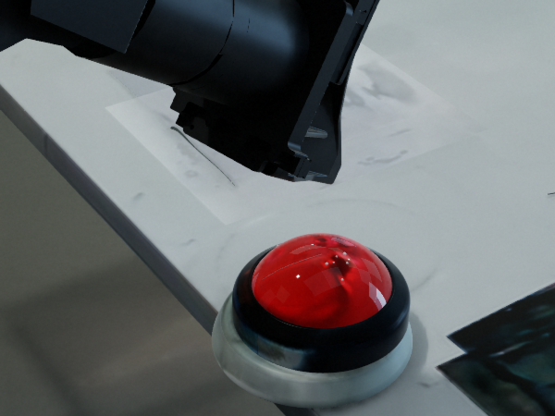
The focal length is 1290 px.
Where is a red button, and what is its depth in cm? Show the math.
Position in the image: (311, 331)
Opposite edges: (215, 320), (408, 320)
Size in pixels = 408 − 215 = 193 px
Actual size ≈ 11.2 cm
Depth = focal length × actual size ÷ size in pixels = 1290 × 11.2 ÷ 193 = 74.9 cm
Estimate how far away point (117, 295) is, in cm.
193.9
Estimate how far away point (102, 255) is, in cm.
201.5
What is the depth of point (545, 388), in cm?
73.6
